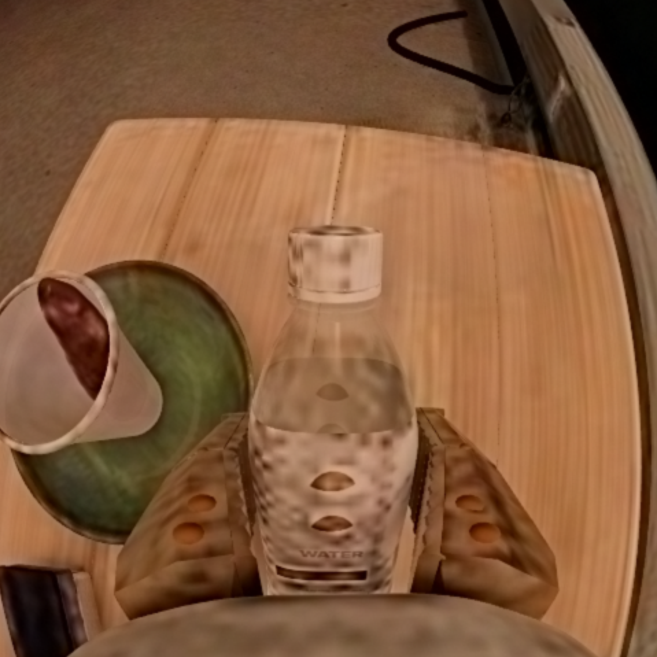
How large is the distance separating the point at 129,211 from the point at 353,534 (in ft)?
1.201

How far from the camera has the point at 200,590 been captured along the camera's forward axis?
0.228 feet

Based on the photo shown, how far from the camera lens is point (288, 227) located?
14.19 inches

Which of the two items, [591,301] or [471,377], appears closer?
[471,377]

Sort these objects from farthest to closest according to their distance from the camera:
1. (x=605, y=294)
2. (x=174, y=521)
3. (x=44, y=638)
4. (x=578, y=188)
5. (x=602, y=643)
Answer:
1. (x=578, y=188)
2. (x=605, y=294)
3. (x=602, y=643)
4. (x=44, y=638)
5. (x=174, y=521)

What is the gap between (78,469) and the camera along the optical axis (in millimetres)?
269

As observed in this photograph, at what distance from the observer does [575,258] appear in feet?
1.151

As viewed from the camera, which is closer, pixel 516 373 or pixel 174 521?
pixel 174 521

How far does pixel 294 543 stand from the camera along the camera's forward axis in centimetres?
13.3

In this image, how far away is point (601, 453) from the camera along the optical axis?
0.287 metres

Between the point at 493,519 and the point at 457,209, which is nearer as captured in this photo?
the point at 493,519

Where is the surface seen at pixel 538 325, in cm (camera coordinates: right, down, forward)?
(18.1, 0.0, 32.7)

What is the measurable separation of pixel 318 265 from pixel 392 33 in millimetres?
1416

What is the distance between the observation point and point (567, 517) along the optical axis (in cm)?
27.1

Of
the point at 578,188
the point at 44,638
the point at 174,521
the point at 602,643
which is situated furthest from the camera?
the point at 578,188

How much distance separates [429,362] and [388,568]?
0.640 feet

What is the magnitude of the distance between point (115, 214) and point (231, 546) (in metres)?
0.386

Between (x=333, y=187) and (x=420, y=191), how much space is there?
83 mm

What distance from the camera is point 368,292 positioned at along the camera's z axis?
0.119m

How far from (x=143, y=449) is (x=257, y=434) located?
210mm

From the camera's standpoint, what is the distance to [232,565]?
0.234 feet

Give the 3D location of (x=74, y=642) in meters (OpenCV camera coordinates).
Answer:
(-0.180, 0.230, 0.199)

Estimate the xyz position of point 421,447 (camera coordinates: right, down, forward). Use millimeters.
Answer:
(30, 39, 129)
